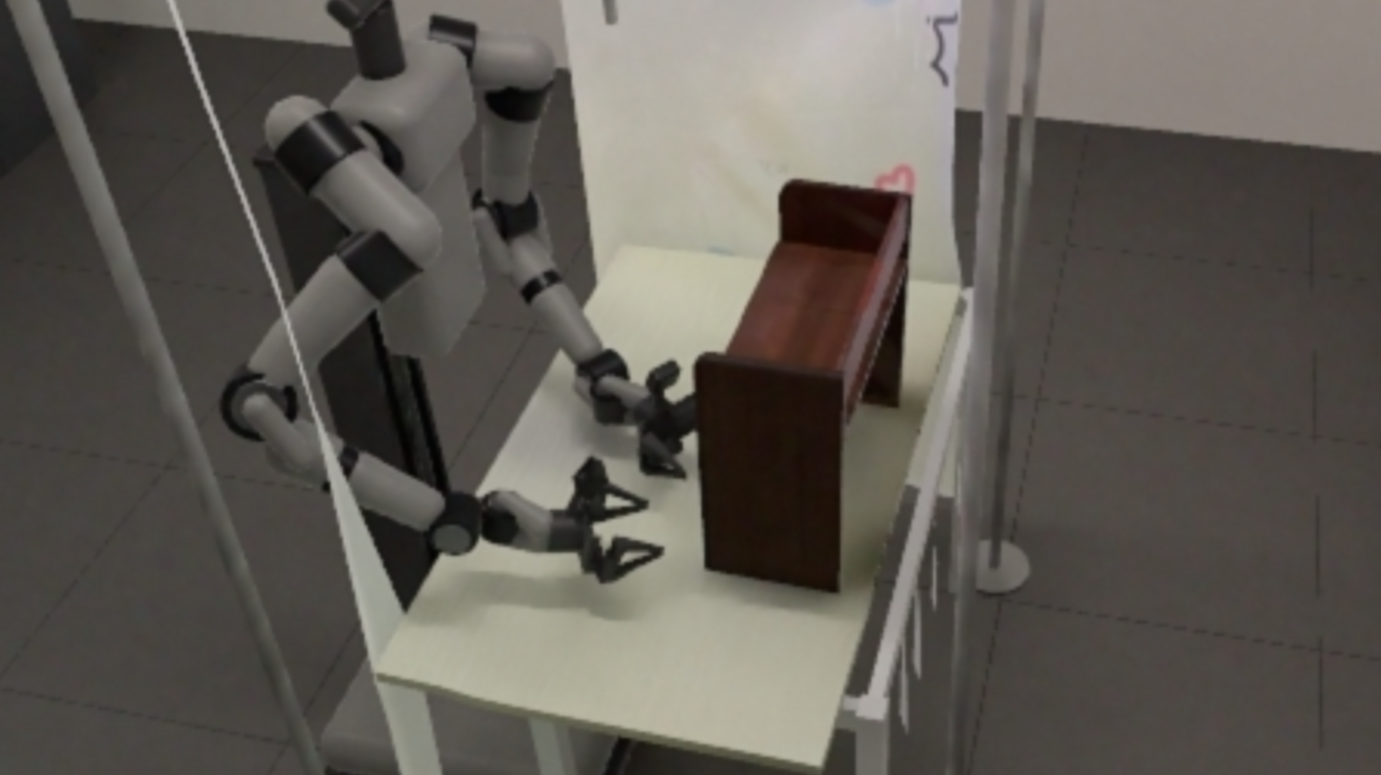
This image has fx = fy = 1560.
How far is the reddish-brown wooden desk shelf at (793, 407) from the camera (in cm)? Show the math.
True size ≈ 54.4 cm
Edge pixels: (771, 579), (823, 182)
Size in the image = √((823 − 771)² + (579 − 182)²) = 400 px
Depth = focal length × true size ÷ size in the image = 1560 × 54.4 ÷ 400 = 212.2 cm
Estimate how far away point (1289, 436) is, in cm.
336.4
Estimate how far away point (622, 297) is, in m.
2.564
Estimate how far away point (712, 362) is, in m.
1.852
